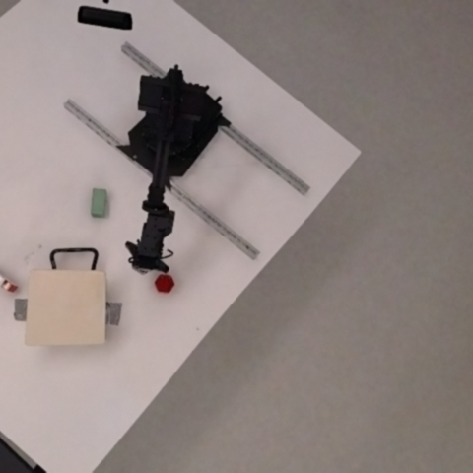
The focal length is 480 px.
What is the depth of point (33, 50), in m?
1.17
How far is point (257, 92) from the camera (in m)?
1.22
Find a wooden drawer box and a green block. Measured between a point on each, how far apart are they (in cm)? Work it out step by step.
Wooden drawer box: pixel (80, 300), depth ~ 95.6 cm
Green block: pixel (100, 196), depth ~ 108.4 cm
Gap in the image plane ~ 21.7 cm
Depth gap = 108.4 - 95.6 = 12.8 cm
Distance = sqrt(gap in the image plane**2 + depth gap**2) = sqrt(21.7**2 + 12.8**2) = 25.2 cm
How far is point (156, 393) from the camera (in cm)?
103.4
